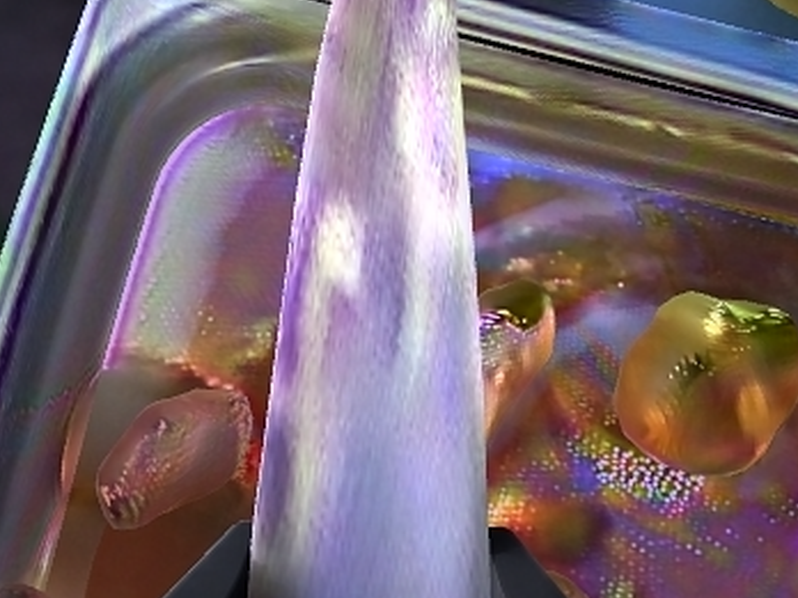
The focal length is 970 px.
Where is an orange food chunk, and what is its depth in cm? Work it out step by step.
Pixel: (721, 386)
Opposite edges: (621, 365), (795, 404)
Span in the image = √((795 − 621)² + (404 − 365)²) = 178 px
Real span ≈ 4.0 cm
Depth = focal length × real span / span in the image = 970 × 4.0 / 178 = 21.8 cm
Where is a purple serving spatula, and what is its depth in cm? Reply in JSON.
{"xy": [329, 594], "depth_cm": 10.0}
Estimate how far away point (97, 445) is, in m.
0.224
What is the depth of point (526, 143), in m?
0.236
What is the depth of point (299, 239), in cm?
11.0
